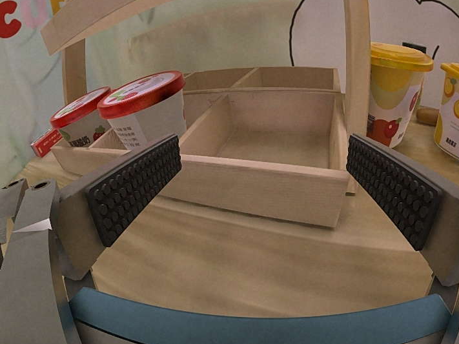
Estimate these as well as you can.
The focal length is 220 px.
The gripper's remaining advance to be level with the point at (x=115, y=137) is 4.2 inches.
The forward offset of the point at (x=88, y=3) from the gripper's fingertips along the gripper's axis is 2.5 inches.
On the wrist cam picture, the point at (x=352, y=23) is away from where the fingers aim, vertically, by 3.5 inches up.
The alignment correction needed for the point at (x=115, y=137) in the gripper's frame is 7.3 inches left and 0.6 inches down.
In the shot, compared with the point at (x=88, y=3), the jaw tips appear lower.
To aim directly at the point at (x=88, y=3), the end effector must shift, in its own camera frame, up.
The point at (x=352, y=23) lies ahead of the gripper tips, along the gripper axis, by 1.3 inches.
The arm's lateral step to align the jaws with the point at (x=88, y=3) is 7.4 inches left.
